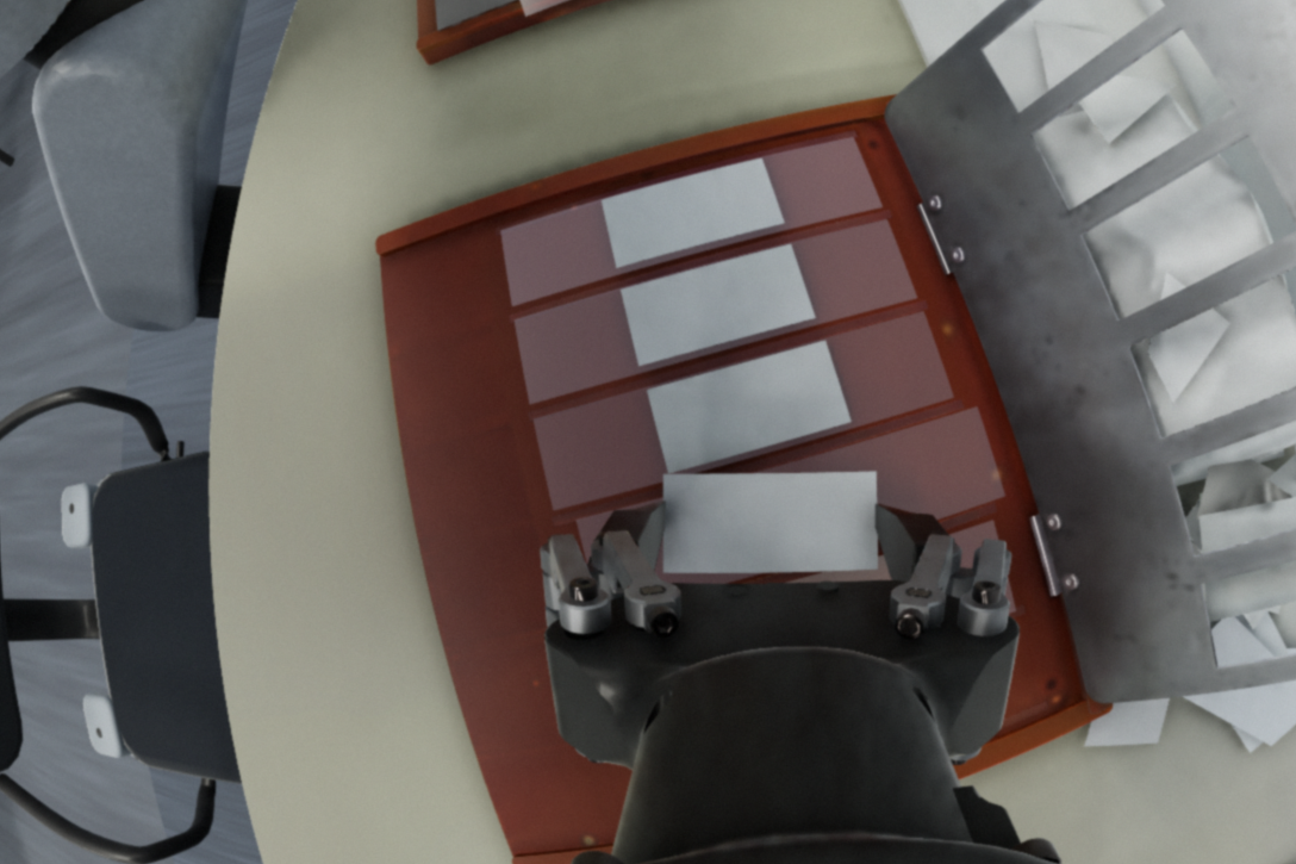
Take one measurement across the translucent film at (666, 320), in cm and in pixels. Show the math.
Physical size ~ 17.1 cm
Edges: (521, 360), (901, 256)
Apparent size = sqrt((901 - 521)**2 + (360 - 256)**2) = 394 px
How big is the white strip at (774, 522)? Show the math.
Physical size ~ 7.5 cm
Edges: (664, 524), (875, 521)
Apparent size = sqrt((875 - 664)**2 + (524 - 521)**2) = 211 px
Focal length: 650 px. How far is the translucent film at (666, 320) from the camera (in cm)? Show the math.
Depth = focal length * physical size / apparent size = 650 * 17.1 / 394 = 28.2 cm
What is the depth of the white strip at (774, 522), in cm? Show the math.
Depth = focal length * physical size / apparent size = 650 * 7.5 / 211 = 23.1 cm
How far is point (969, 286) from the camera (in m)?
0.26
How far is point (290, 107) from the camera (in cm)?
33.1
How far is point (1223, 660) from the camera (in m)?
0.23
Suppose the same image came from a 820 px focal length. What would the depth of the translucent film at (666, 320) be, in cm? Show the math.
Depth = focal length * physical size / apparent size = 820 * 17.1 / 394 = 35.6 cm
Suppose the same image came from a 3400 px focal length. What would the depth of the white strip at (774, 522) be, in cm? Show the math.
Depth = focal length * physical size / apparent size = 3400 * 7.5 / 211 = 120.9 cm
